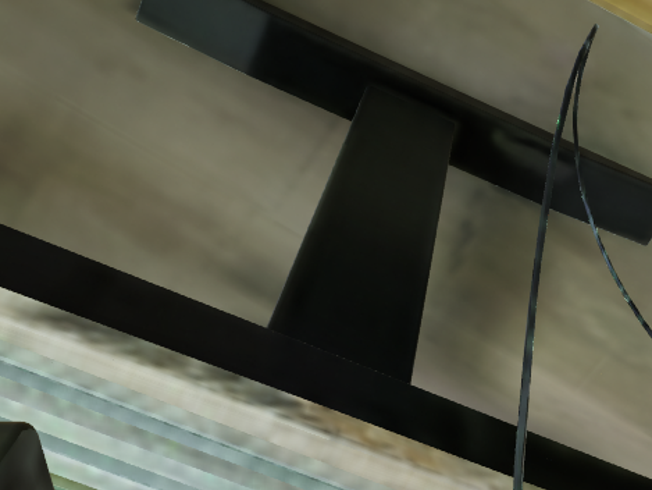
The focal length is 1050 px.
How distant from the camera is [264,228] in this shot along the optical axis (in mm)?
1328

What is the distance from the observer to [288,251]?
1.338 m

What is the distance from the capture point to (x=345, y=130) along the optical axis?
49.07 inches

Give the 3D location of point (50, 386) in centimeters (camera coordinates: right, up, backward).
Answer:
(-13.8, -7.1, -59.5)

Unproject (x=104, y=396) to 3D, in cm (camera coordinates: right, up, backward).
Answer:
(-11.0, -7.7, -59.1)

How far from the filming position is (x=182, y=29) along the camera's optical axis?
3.729 feet

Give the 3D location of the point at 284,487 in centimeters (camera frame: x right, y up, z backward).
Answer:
(-1.9, -12.6, -58.0)

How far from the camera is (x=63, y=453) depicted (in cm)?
58.9

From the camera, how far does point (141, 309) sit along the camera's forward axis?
65.1 centimetres

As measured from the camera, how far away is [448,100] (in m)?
1.115

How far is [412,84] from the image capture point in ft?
3.651

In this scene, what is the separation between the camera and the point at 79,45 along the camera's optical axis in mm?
1254
